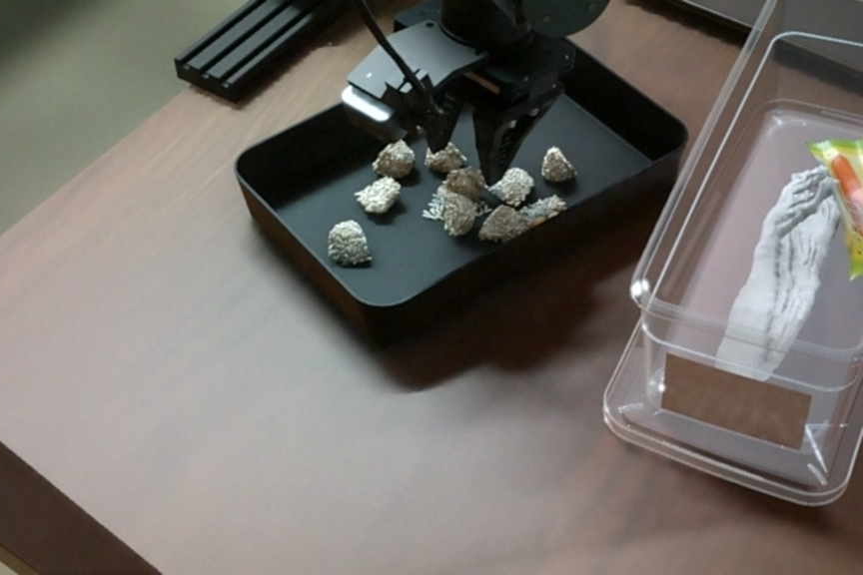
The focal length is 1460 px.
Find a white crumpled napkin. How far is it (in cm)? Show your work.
Location: (796, 248)
Edges: (760, 237), (824, 261)
Apparent size = sqrt((824 - 760)**2 + (261 - 237)**2) = 68 px
Real size ~ 4.4 cm
Distance from the camera = focal length * real size / apparent size = 1460 * 4.4 / 68 = 94.5 cm
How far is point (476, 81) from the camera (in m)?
0.896
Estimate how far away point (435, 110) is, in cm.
85.6
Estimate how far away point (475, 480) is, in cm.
84.8
